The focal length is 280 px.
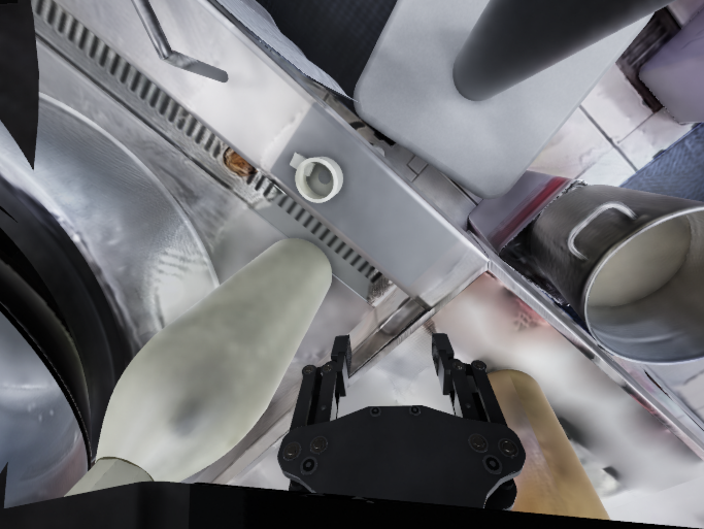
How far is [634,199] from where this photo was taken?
0.424 metres

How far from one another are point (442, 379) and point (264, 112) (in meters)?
0.243

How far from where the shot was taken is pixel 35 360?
0.376m

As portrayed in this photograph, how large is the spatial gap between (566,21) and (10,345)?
0.716 meters

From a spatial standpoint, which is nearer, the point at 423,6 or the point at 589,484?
the point at 589,484

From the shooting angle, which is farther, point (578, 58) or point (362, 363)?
point (578, 58)

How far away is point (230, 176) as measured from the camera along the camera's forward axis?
335mm

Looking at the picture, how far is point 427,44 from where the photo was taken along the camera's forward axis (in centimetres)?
60.4

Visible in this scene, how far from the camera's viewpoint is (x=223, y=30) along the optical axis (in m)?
0.218

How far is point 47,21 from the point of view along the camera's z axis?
0.992 feet

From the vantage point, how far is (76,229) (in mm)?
283

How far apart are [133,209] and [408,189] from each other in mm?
301

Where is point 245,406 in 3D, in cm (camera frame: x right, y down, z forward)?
(-6.3, 8.6, 17.3)

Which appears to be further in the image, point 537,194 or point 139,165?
point 537,194

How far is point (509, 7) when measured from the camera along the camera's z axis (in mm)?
284

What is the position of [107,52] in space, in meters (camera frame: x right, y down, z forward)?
(-0.256, -0.224, 0.304)

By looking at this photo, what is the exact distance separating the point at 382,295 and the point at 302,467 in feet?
0.888
